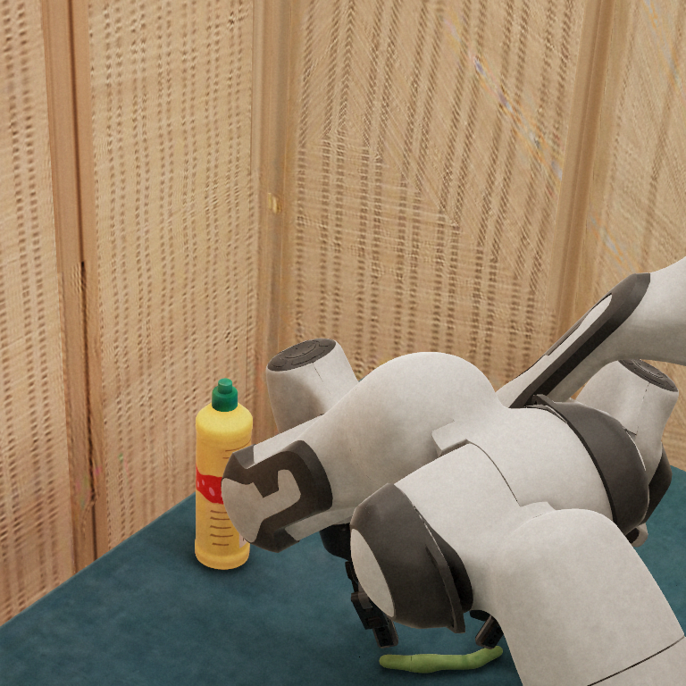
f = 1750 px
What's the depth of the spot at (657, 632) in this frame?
Approximately 3.6 feet

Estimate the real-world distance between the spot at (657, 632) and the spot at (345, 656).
Approximately 2.6 feet

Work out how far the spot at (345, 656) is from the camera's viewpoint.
Approximately 6.1 feet

